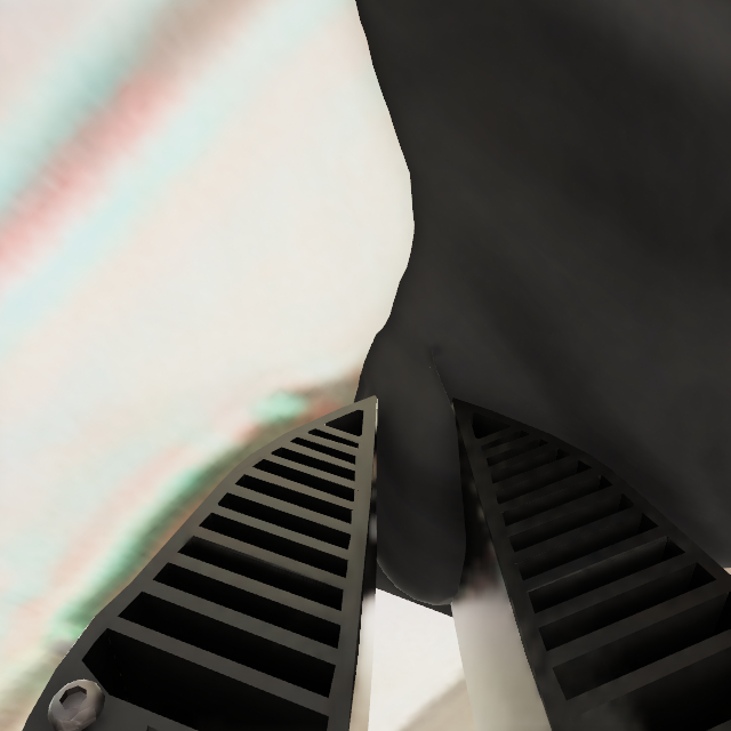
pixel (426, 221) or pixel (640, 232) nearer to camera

pixel (640, 232)

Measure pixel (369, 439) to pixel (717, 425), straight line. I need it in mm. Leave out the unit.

43

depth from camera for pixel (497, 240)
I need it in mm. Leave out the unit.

76

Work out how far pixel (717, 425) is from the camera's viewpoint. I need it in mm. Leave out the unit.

84

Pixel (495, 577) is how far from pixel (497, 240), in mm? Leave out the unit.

36

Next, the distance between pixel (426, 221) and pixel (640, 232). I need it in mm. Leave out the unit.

29

